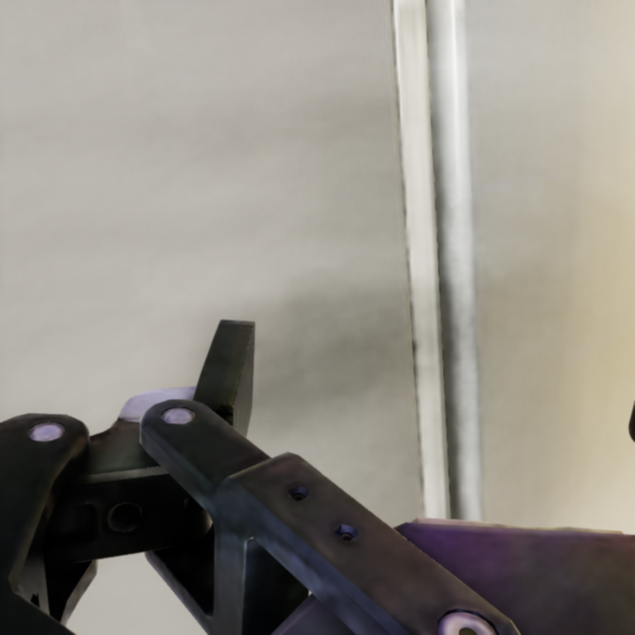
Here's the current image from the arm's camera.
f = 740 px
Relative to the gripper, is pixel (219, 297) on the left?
yep
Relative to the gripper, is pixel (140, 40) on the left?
yep
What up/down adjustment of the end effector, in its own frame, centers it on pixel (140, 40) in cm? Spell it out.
up: seven centimetres
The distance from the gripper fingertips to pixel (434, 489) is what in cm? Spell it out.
fourteen centimetres
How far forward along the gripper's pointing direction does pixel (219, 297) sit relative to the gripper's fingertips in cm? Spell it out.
three centimetres
